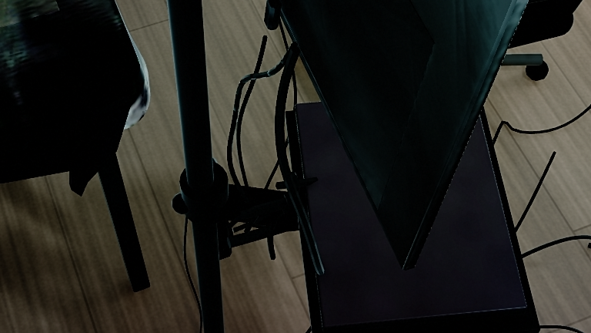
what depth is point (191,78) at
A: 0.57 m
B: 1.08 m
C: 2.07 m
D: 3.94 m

B

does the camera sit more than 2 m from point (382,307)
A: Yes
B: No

B

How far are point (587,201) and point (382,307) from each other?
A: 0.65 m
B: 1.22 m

B

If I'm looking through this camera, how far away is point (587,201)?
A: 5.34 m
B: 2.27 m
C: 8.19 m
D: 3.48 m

B

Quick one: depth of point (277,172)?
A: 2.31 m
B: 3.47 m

A

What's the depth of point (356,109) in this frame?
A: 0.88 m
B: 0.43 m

A

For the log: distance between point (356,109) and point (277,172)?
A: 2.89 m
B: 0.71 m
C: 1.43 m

C

